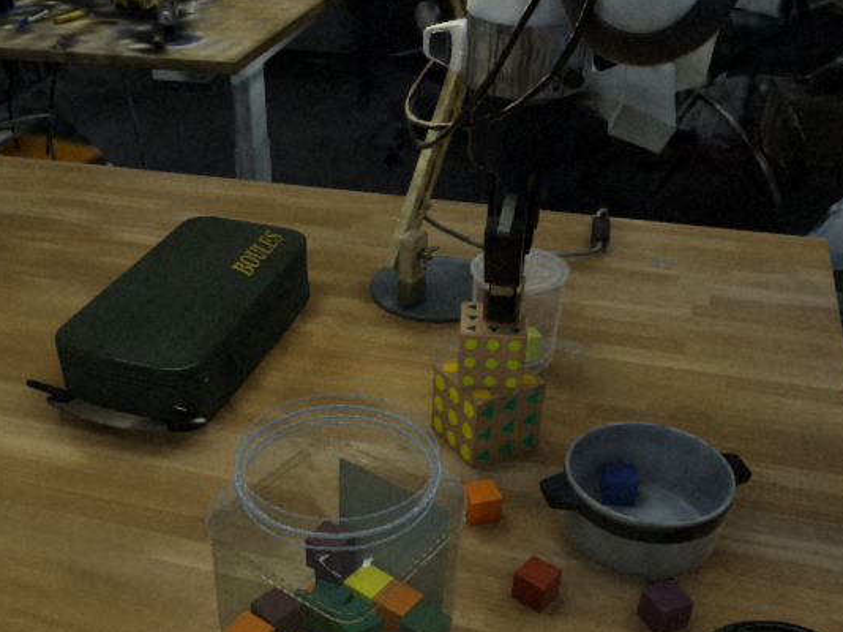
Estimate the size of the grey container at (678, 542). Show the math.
Real size ≈ 12.4 cm
Edge pixels: (565, 456), (718, 536)
Size in pixels = √((718 - 565)² + (536 - 456)²) = 173 px
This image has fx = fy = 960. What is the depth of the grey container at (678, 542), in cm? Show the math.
Depth = focal length · real size / size in pixels = 960 · 12.4 / 173 = 68.8 cm
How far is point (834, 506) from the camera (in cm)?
78.2
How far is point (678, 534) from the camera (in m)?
0.686
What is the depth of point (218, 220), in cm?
108.4
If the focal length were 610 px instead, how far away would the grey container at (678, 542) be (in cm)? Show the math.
Depth = focal length · real size / size in pixels = 610 · 12.4 / 173 = 43.7 cm
